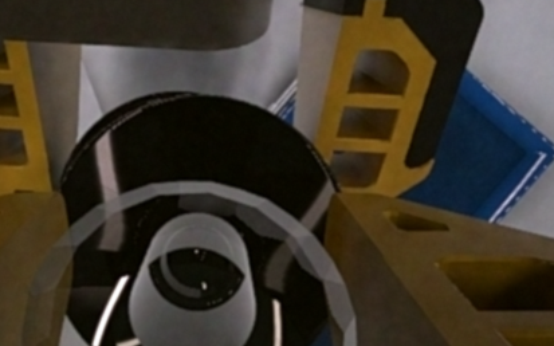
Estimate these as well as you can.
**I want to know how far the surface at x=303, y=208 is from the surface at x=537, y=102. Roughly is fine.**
~7 in

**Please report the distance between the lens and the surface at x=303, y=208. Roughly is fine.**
~4 in

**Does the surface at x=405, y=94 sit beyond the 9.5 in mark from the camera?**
no

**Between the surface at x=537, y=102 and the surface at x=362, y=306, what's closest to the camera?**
the surface at x=362, y=306

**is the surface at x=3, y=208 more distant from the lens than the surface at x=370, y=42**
no

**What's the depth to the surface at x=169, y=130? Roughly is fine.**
~4 in

